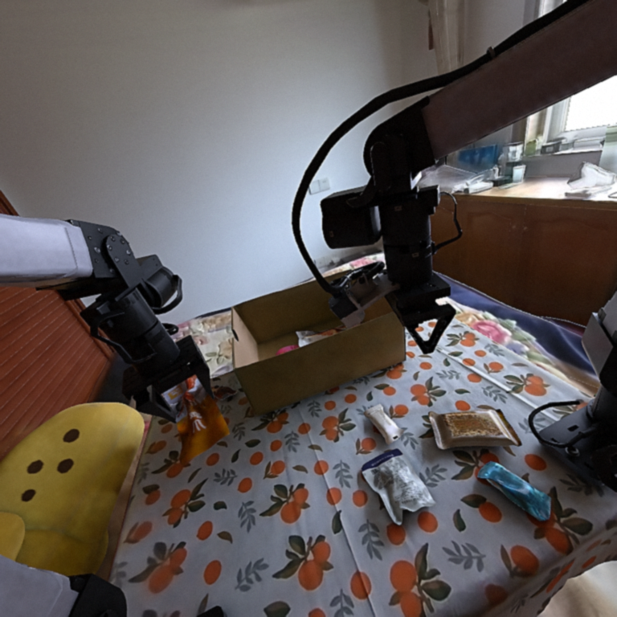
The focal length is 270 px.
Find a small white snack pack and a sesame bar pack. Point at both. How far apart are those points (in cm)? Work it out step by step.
Small white snack pack: pixel (391, 432), depth ≈ 41.0 cm
Sesame bar pack: pixel (443, 424), depth ≈ 39.9 cm
Difference in the image plane ≈ 7.5 cm
Depth difference = 41.0 − 39.9 = 1.1 cm
Total distance = √(difference in the image plane² + depth difference²) = √(7.5² + 1.1²) = 7.6 cm
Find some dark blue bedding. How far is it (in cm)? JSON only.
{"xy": [562, 350], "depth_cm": 80.6}
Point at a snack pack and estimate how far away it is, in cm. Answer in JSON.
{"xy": [406, 484], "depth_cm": 34.3}
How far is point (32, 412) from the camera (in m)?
0.753
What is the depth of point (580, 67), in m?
0.202
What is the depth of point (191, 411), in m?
0.398
